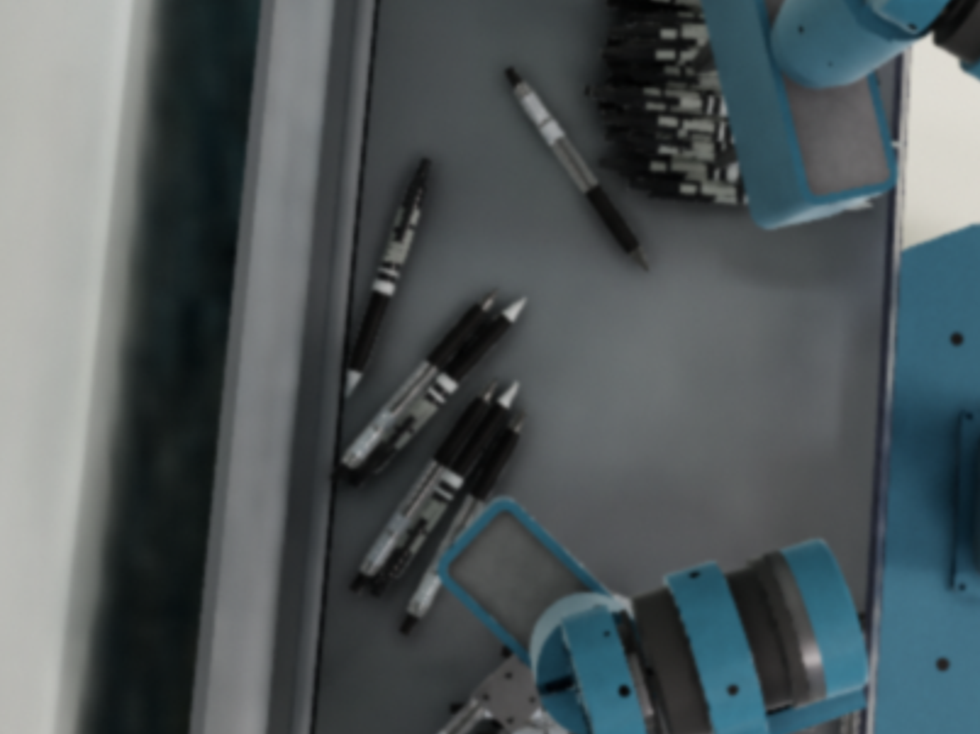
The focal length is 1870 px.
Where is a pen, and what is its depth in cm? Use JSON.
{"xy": [476, 408], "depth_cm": 104.8}
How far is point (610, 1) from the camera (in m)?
1.082
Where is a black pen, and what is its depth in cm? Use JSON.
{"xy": [488, 425], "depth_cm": 104.8}
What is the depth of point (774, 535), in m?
1.068
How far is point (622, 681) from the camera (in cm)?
64.8
